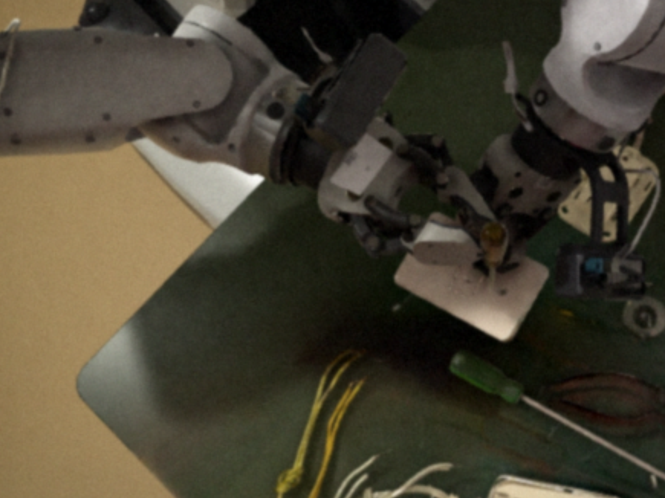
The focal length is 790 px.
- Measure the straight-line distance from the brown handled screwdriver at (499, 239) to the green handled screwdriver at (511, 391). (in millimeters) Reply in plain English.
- Looks like 212 millimeters.
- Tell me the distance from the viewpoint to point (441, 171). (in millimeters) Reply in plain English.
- About 535 millimeters from the camera.
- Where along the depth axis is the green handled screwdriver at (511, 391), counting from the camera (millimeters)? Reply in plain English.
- I'd estimate 670 millimeters.
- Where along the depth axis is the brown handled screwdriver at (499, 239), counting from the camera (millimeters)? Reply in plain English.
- 507 millimeters or so.
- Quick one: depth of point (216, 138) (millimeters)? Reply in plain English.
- 592 millimeters.
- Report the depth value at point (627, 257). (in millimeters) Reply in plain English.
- 552 millimeters or so.
